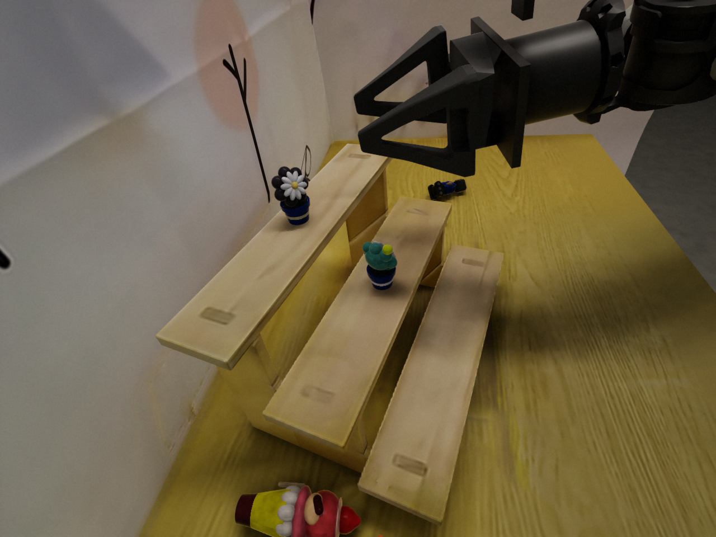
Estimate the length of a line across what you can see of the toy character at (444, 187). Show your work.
Physical span ~ 6.2 cm
Edge pixels: (429, 192), (465, 181)
Span in the image = sqrt((465 - 429)**2 + (192 - 181)**2) = 38 px
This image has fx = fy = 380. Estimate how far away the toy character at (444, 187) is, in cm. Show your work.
Depth = focal length * physical span / span in the image = 380 * 6.2 / 38 = 62.0 cm
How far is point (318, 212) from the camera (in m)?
0.325
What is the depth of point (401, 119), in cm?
24.0
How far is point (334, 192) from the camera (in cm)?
34.7
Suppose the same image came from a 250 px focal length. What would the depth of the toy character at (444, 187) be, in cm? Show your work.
Depth = focal length * physical span / span in the image = 250 * 6.2 / 38 = 40.8 cm
